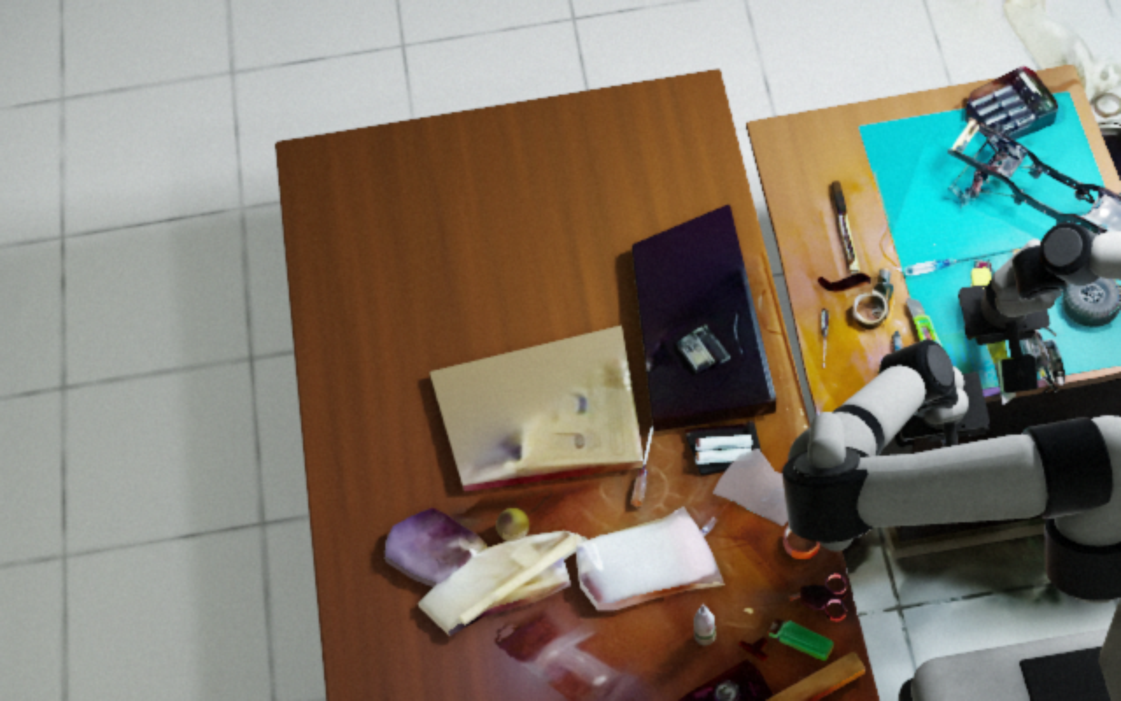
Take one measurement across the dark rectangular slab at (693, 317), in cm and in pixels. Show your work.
Physical span ≈ 15.1 cm
Opposite edges: (641, 325), (754, 308)
Span in the image = √((754 - 641)² + (325 - 308)²) = 114 px
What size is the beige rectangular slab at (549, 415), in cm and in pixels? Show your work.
Physical span ≈ 24.6 cm
Opposite edges: (448, 440), (633, 395)
Span in the image = √((633 - 448)² + (440 - 395)²) = 190 px
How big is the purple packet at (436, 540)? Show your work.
Physical span ≈ 9.0 cm
Opposite edges: (412, 578), (451, 519)
Span in the image = √((451 - 412)² + (578 - 519)²) = 71 px
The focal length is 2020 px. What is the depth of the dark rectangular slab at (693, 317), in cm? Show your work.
Depth = focal length × physical span / span in the image = 2020 × 15.1 / 114 = 267.6 cm
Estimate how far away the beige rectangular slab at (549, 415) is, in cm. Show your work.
Depth = focal length × physical span / span in the image = 2020 × 24.6 / 190 = 261.5 cm
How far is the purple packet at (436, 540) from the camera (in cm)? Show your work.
Depth = focal length × physical span / span in the image = 2020 × 9.0 / 71 = 256.1 cm
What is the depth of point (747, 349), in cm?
262.4
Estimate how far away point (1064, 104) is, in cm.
282.2
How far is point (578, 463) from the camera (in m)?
2.57
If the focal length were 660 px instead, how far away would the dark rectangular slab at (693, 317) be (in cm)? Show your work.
Depth = focal length × physical span / span in the image = 660 × 15.1 / 114 = 87.4 cm
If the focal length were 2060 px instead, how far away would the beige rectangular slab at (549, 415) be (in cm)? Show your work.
Depth = focal length × physical span / span in the image = 2060 × 24.6 / 190 = 266.7 cm
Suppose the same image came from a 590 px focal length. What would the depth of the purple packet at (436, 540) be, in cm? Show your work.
Depth = focal length × physical span / span in the image = 590 × 9.0 / 71 = 74.8 cm
